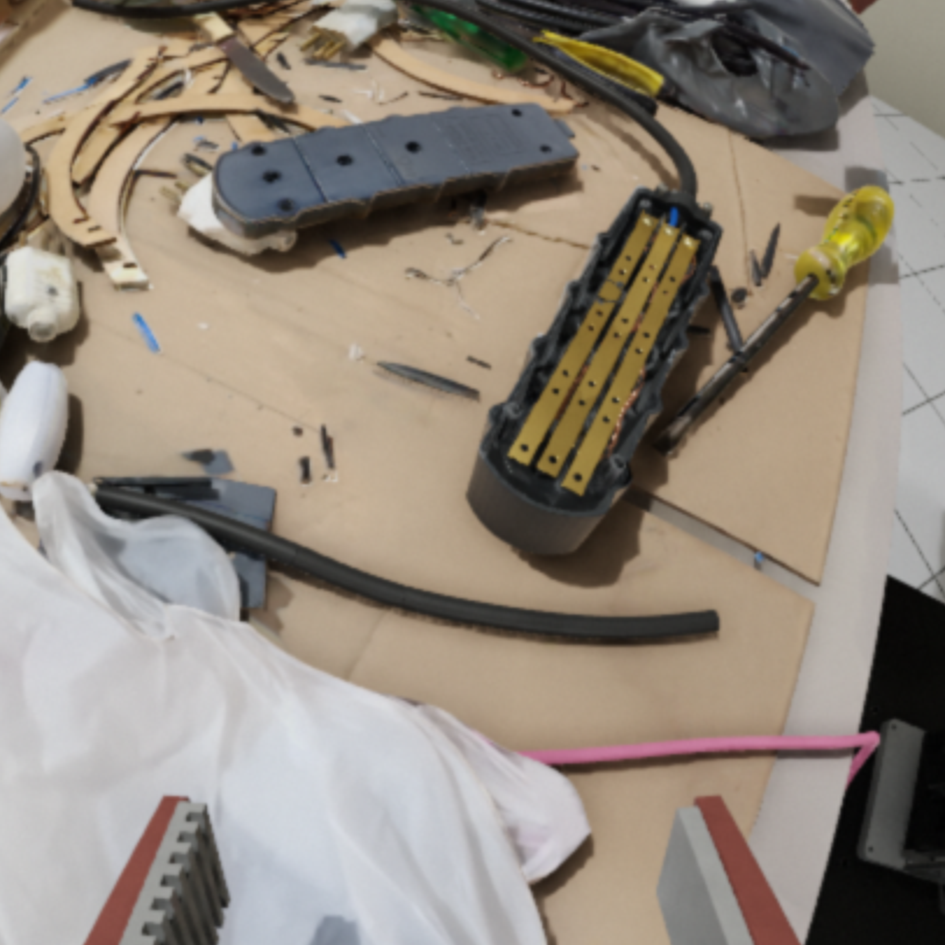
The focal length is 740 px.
How far is the brass contact strips near (680, 261) from where the fingertips are (m)?
=> 0.249 metres.
Are your fingers closer to the cream plug near (54, 308) or the curved tan strip near (380, 47)?
=> The cream plug.
How far in front of the end effector tip, along its axis, is the yellow handled screwdriver near (862, 205) (m)?
=> 0.296 metres.
Fingertips to the black cable near (701, 620), what's the distance (m)?
=> 0.176 metres.
find the forward offset of the spot at (883, 287) from the fingertips along the gripper's axis
Measure in m.
=> 0.308 metres.
If I wanted my jaws lined up with the dark grey housing cover near (389, 166), how far would I slide sideways (m)?
=> Left by 0.023 metres.
left/right + up/down from the gripper's centerline to the spot at (883, 287)
Measure in m.
=> Right by 0.251 metres; up by 0.082 metres.
left/right distance from the fingertips to the yellow handled screwdriver near (862, 205)
Measure in m.
=> Right by 0.226 metres.
